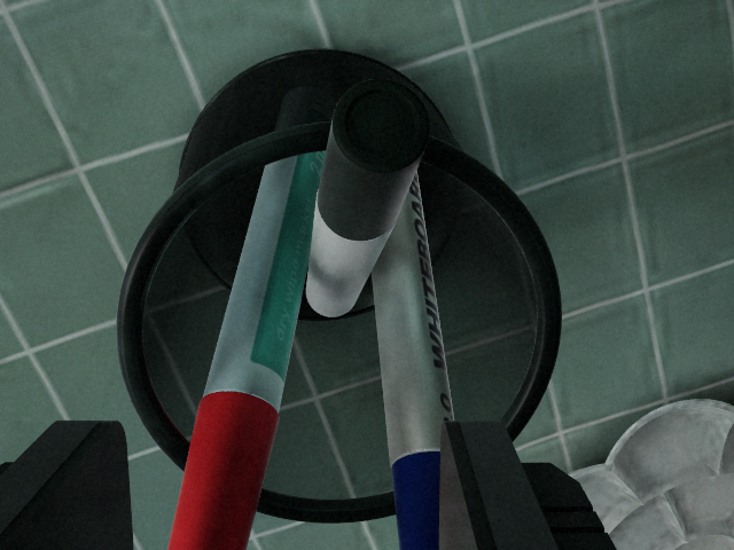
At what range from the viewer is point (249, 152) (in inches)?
5.96

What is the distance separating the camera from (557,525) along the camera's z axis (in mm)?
81

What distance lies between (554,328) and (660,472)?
17.0cm

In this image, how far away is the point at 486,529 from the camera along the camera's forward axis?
2.85 inches

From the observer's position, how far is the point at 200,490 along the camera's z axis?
16.2 centimetres

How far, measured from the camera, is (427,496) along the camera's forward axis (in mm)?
171

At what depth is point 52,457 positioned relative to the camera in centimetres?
8.7

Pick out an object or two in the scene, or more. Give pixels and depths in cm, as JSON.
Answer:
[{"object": "white marker", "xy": [349, 265], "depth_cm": 18.0}]

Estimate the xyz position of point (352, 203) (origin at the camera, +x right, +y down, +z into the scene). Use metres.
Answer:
(-0.002, -0.012, 0.137)

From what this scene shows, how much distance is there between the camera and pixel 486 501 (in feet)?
0.254

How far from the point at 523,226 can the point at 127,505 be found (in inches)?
3.64

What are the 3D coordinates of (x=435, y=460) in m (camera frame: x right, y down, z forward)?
(0.014, 0.038, 0.176)

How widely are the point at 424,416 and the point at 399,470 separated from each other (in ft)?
0.041

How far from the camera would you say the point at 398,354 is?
0.624 ft

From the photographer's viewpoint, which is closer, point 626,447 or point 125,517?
point 125,517

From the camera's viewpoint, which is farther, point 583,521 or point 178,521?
point 178,521

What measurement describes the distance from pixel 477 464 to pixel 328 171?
0.064 meters

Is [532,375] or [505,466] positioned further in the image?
[532,375]
